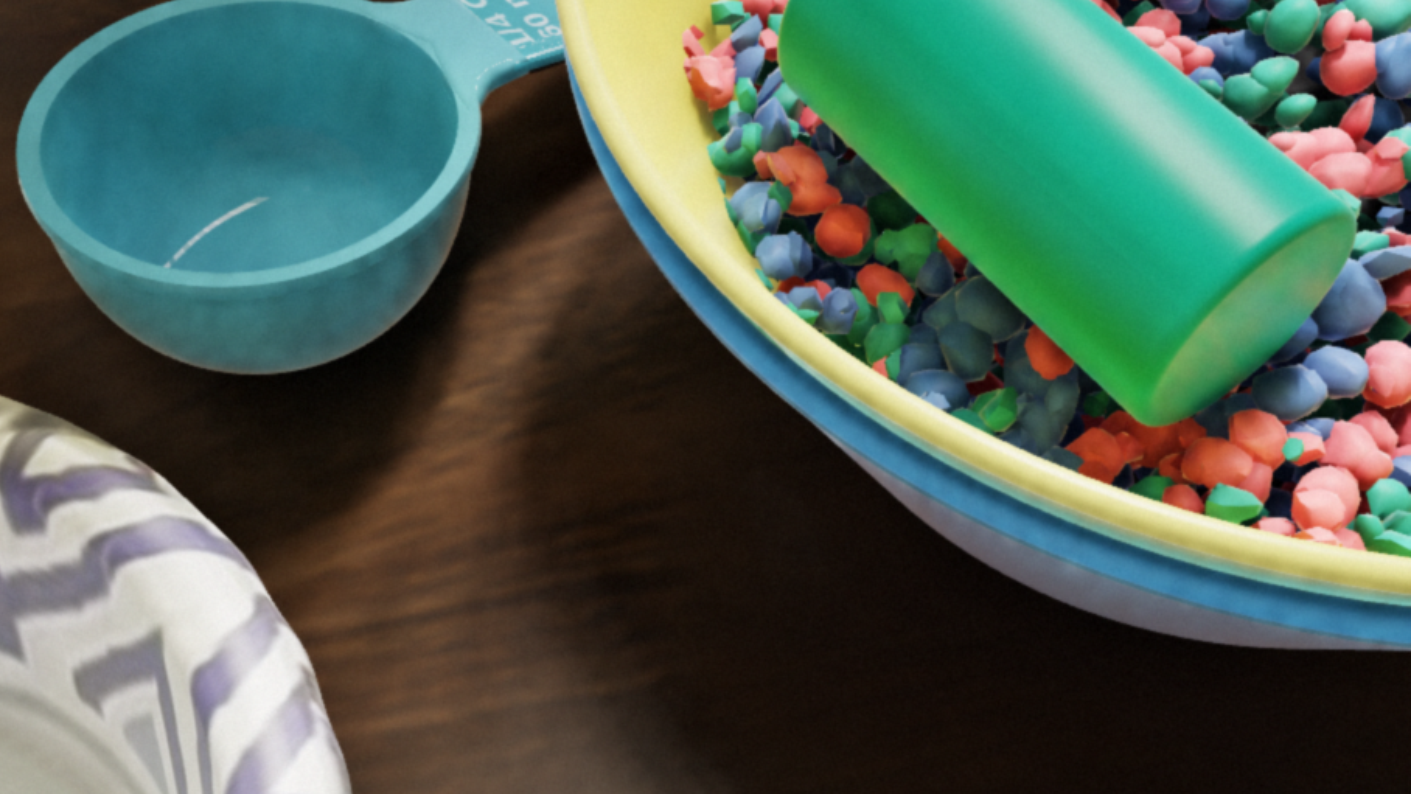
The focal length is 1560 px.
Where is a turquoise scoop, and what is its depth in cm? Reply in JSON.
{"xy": [249, 148], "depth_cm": 24.7}
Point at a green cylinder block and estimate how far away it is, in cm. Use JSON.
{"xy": [1060, 95], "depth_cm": 15.6}
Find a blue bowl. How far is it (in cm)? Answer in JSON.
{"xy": [1029, 557], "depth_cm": 15.2}
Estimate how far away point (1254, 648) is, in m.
0.201
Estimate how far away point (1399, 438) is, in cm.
16.9
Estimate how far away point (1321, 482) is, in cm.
16.1
